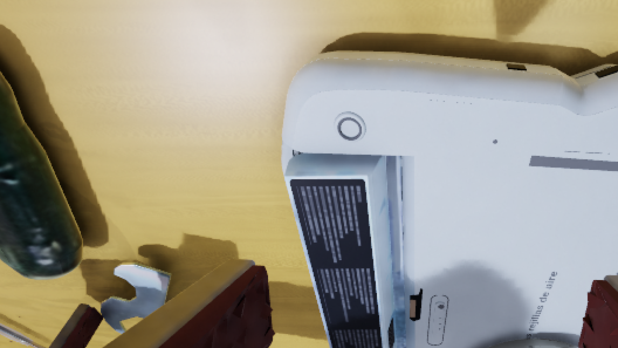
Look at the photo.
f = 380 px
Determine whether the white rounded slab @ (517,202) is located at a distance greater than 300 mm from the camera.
no
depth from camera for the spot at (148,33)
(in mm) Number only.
179
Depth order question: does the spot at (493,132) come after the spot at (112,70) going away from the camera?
no
